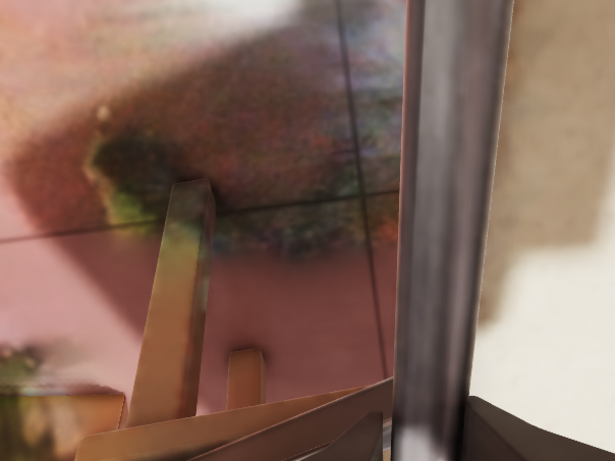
Which one's further back, the spot at pixel (281, 393) or the spot at pixel (444, 276)? The spot at pixel (281, 393).
Which is closer: the spot at pixel (166, 415), the spot at pixel (97, 262)? The spot at pixel (166, 415).
Pick the farther one: the spot at pixel (467, 365) or the spot at pixel (31, 318). The spot at pixel (31, 318).
If I'm looking through this camera, how far away is the spot at pixel (111, 407) (cm)? ~68.7 centimeters.
